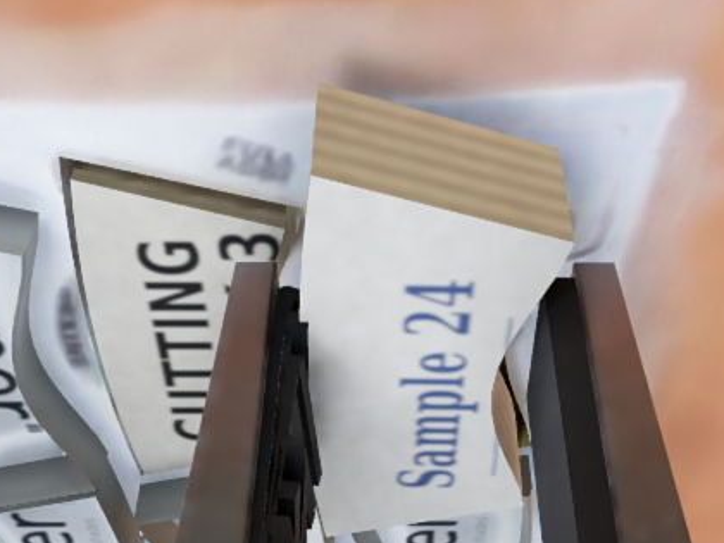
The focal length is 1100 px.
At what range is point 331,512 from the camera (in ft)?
0.399

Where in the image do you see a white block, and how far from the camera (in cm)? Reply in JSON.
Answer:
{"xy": [393, 321], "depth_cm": 9.8}

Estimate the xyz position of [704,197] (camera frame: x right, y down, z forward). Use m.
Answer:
(0.036, -0.008, 0.114)

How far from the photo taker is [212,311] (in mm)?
128

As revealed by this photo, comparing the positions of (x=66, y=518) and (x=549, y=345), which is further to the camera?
(x=66, y=518)

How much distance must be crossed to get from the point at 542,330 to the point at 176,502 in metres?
0.068

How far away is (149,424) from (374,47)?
6.6cm

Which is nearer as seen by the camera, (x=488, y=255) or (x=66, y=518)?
(x=488, y=255)

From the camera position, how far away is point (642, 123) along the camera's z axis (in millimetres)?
107

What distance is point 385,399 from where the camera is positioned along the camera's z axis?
0.106 m

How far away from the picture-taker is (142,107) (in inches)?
4.20

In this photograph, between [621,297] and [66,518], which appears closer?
[621,297]

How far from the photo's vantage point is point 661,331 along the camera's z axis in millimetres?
130

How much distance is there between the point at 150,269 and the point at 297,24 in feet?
0.121

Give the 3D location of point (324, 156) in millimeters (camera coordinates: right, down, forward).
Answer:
(-3, -9, 88)

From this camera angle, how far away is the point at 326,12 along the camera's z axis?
9.9cm

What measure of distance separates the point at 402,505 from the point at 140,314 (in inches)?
1.47

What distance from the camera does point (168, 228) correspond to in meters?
0.118
